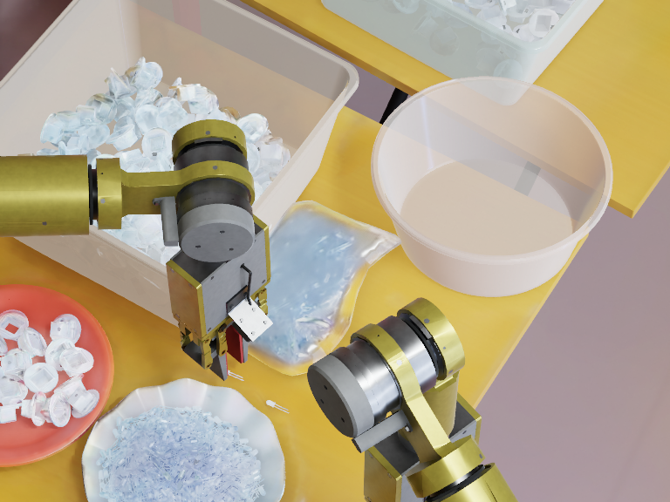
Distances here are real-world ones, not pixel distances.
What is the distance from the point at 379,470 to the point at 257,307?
303 mm

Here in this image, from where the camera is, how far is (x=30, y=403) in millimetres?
2064

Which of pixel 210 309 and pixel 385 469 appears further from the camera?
pixel 210 309

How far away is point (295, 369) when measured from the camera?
6.911 feet

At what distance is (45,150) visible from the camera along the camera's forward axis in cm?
219.5

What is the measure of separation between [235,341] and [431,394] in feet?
1.540

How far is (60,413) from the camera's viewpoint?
2077 mm

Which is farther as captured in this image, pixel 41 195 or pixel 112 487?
pixel 112 487

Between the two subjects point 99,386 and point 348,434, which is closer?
point 348,434

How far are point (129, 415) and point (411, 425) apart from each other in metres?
0.545

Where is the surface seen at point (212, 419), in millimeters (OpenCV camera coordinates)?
(-118, 163, 2070)

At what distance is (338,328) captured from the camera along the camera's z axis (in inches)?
83.49

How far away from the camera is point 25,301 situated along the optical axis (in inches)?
84.19

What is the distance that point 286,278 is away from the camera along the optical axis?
2.144 meters

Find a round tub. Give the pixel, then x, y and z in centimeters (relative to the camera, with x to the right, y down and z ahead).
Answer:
[479,217], at (14.9, -3.5, 221.8)

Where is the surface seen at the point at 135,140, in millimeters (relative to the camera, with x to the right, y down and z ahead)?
(-201, -111, 2158)

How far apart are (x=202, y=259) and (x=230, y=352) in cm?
34.7

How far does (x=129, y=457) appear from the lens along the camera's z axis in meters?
2.043
